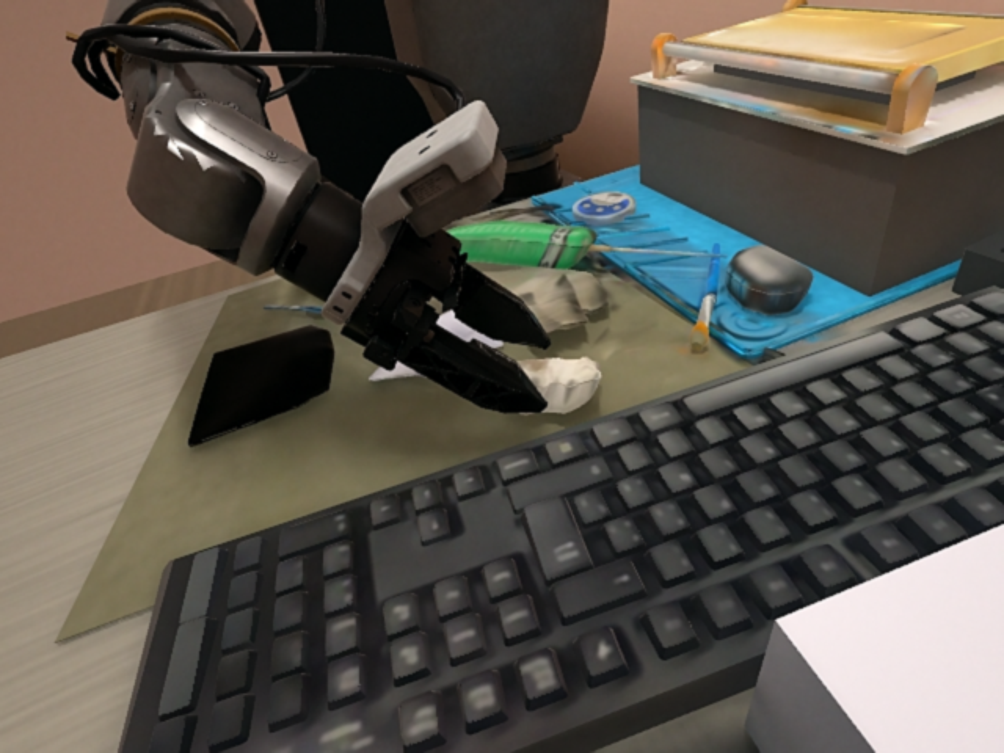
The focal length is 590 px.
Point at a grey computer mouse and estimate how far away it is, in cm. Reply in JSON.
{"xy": [766, 289], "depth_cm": 35.3}
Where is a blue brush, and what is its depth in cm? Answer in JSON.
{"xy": [700, 333], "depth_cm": 34.2}
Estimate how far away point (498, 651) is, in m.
0.204
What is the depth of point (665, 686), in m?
0.184
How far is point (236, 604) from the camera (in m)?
0.240
